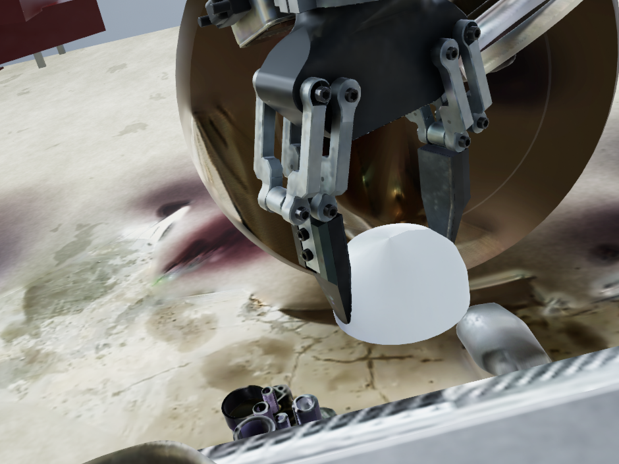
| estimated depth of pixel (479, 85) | 25.5 centimetres. |
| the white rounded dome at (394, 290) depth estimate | 26.0 centimetres. |
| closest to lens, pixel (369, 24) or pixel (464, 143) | Pixel (369, 24). |
